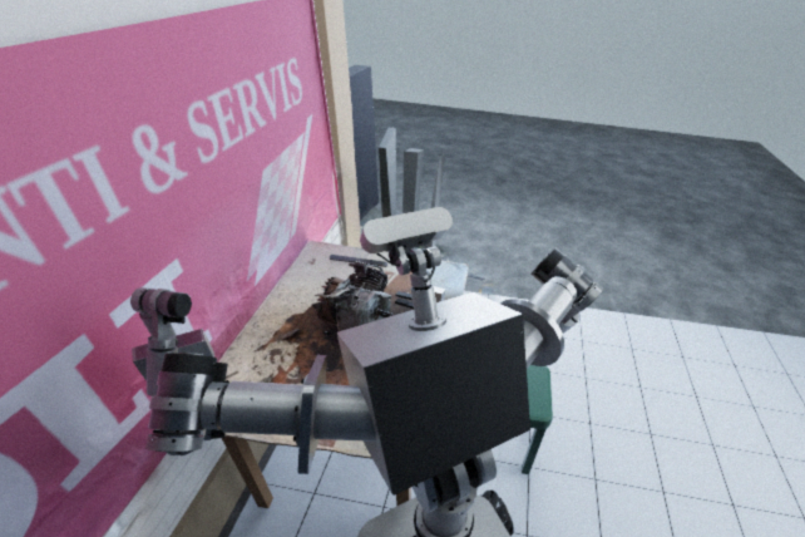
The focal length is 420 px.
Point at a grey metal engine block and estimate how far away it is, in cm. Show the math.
Position in the image: (339, 310)
Edge pixels: (327, 323), (368, 264)
Apparent size = √((368 - 327)² + (323 - 264)²) = 72 px
Physical size ≈ 24.7 cm
Depth = focal length · physical size / apparent size = 420 · 24.7 / 72 = 144.1 cm
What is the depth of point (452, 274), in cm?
183.2
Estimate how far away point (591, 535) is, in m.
1.699
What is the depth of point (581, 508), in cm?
177.6
